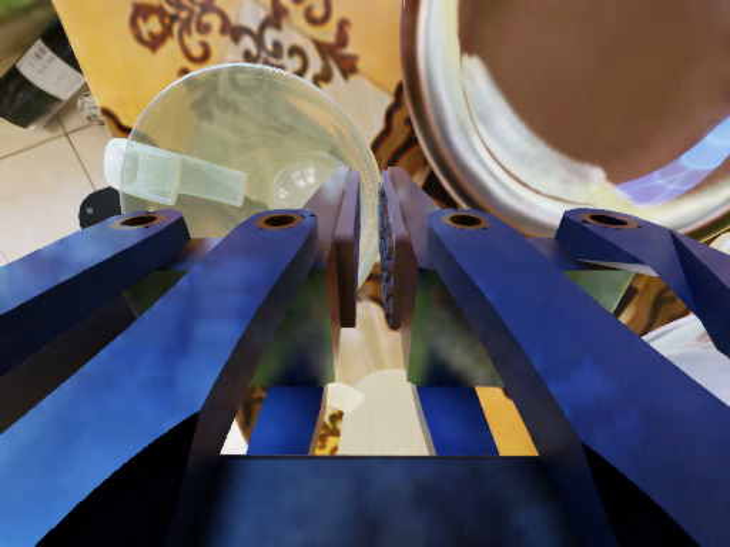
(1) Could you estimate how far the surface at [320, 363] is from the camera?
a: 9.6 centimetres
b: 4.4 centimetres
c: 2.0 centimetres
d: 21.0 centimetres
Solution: b: 4.4 centimetres
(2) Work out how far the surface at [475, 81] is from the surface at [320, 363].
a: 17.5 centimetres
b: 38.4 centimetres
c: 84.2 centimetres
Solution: a: 17.5 centimetres
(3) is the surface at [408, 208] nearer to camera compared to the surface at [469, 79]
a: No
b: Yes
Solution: b: Yes
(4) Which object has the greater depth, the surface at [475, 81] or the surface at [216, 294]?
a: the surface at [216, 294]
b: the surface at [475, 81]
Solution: b: the surface at [475, 81]
